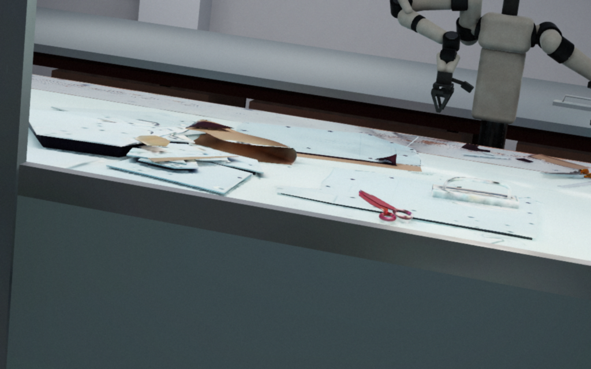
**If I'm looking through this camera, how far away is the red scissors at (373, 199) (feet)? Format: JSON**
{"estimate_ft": 11.2}

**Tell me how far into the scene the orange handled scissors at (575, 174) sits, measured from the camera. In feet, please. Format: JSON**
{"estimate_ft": 13.5}

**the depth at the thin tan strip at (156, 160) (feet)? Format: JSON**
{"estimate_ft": 11.5}

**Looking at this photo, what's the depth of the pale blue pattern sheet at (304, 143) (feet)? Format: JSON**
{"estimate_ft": 13.6}

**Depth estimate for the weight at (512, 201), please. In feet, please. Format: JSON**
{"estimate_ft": 11.6}

